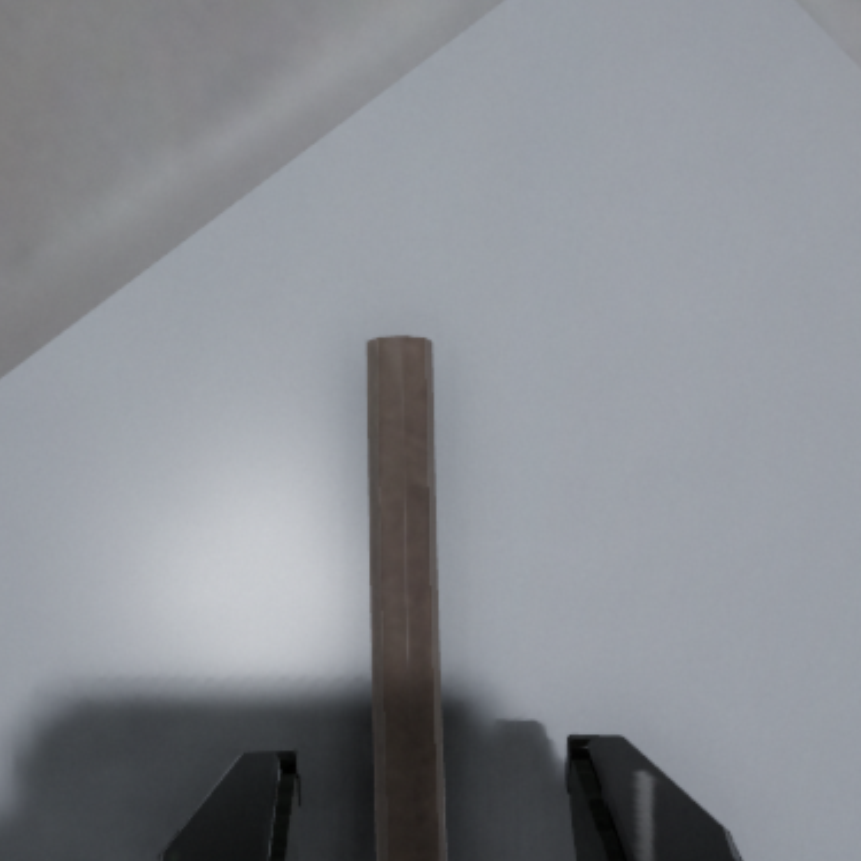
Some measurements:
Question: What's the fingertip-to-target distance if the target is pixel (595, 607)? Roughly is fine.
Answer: 4 cm away.

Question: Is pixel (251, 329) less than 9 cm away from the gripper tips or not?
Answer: Yes.

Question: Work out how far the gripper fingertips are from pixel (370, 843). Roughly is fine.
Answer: About 3 cm.

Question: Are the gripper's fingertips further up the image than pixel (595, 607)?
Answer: No.

